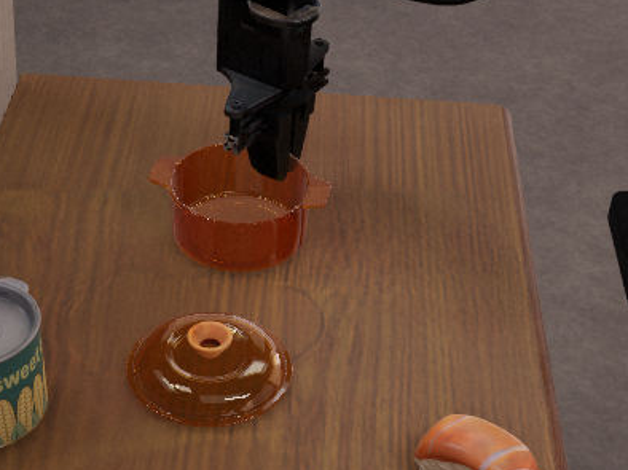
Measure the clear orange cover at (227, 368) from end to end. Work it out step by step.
True size ≈ 8.8 cm
Opposite edges: (126, 368), (292, 368)
Size in the image = 292 − 126 = 166 px
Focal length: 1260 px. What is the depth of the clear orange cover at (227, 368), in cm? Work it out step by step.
Distance = focal length × true size ÷ size in the image = 1260 × 8.8 ÷ 166 = 66.8 cm
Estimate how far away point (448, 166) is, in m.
0.833
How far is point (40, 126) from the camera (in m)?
0.843
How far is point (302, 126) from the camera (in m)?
0.758
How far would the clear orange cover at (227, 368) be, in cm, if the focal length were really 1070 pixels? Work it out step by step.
Distance = focal length × true size ÷ size in the image = 1070 × 8.8 ÷ 166 = 56.7 cm
